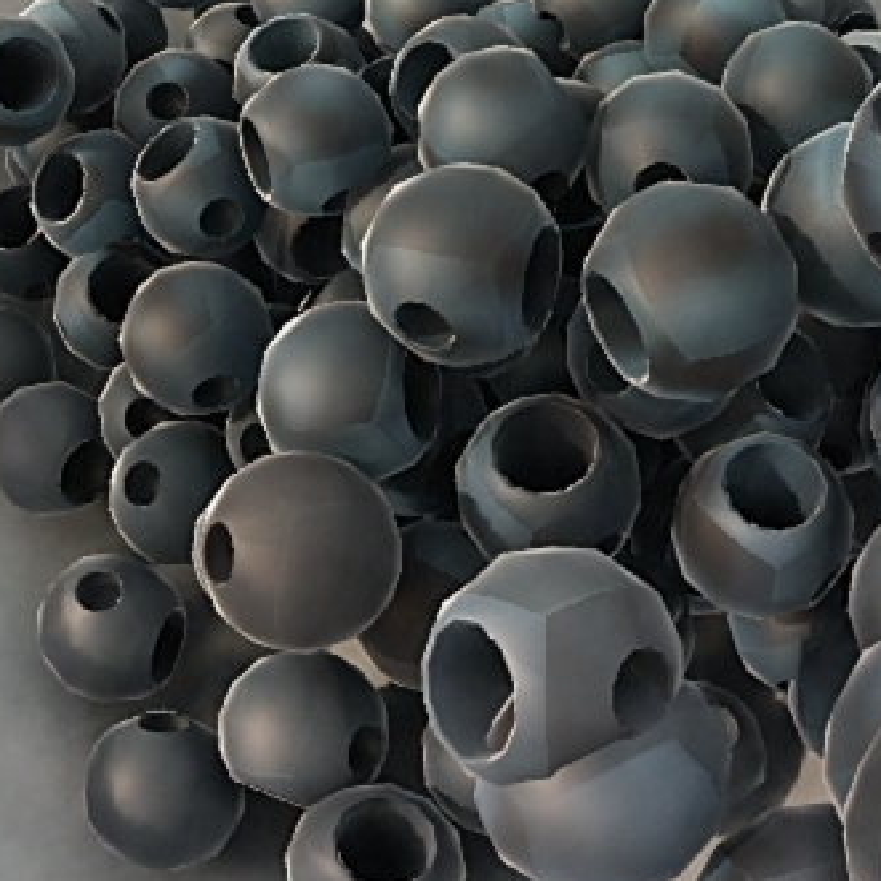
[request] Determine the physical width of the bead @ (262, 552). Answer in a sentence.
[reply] The true width of the bead @ (262, 552) is 1.7 cm.
